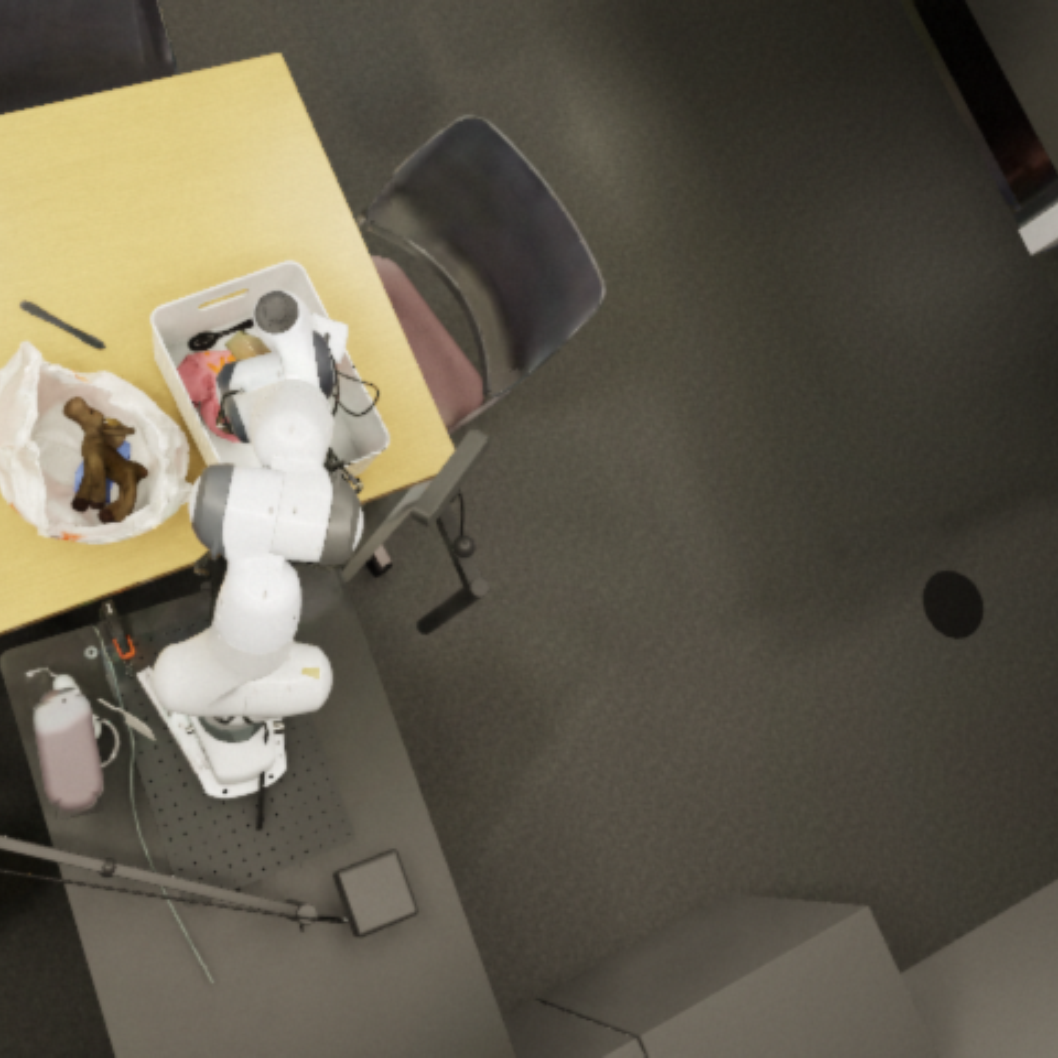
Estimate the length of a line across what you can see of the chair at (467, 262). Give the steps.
Physical size: about 48.3 cm
Edges: (401, 165), (539, 367)
Size in pixels = sqrt((539 - 401)^2 + (367 - 165)^2) = 245 px
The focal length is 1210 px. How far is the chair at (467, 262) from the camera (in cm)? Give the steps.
Distance from the camera = focal length * physical size / size in pixels = 1210 * 48.3 / 245 = 238.5 cm
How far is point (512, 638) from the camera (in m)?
3.30
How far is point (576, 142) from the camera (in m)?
3.74
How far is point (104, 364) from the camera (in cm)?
217.0
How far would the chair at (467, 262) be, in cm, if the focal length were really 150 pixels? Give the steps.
Distance from the camera = focal length * physical size / size in pixels = 150 * 48.3 / 245 = 29.6 cm
